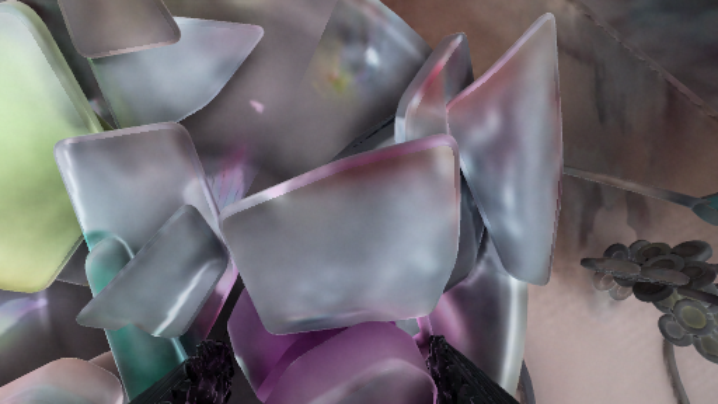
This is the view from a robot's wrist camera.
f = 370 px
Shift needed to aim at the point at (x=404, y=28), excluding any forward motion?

right by 20 mm, up by 78 mm

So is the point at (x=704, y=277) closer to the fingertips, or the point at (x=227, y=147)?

the point at (x=227, y=147)

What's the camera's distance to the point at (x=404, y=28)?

89 mm

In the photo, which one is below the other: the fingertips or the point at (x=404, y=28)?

the fingertips

